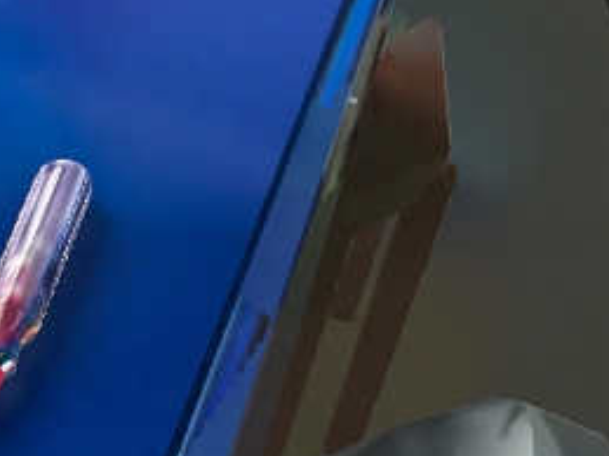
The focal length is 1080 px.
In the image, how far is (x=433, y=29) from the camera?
1.038m

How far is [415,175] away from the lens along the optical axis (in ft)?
2.968

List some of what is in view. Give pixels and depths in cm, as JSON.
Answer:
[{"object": "clear screwdriver", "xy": [38, 240], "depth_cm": 30.3}]

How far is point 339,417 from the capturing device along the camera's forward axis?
1.166m

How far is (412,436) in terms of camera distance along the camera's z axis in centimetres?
43.5

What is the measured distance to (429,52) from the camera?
100.8 cm
